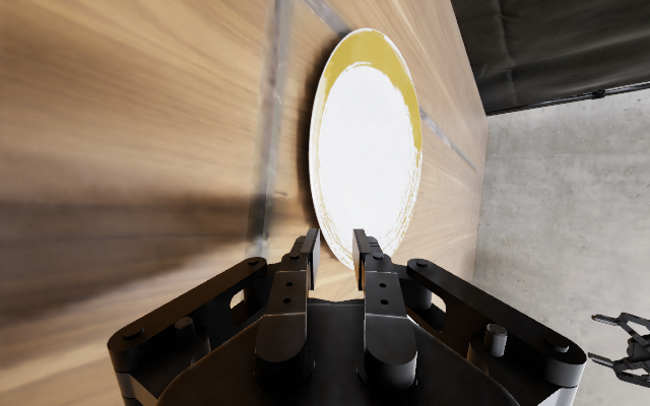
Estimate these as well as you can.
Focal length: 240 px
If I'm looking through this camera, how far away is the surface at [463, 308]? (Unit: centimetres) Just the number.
8.3
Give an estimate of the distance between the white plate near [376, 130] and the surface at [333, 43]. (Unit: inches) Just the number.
4.2
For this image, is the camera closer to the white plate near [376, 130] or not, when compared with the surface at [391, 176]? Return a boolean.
True
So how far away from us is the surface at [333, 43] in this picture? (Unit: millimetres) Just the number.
224
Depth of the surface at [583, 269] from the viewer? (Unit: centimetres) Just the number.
94.9
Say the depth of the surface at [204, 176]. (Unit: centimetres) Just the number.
14.3
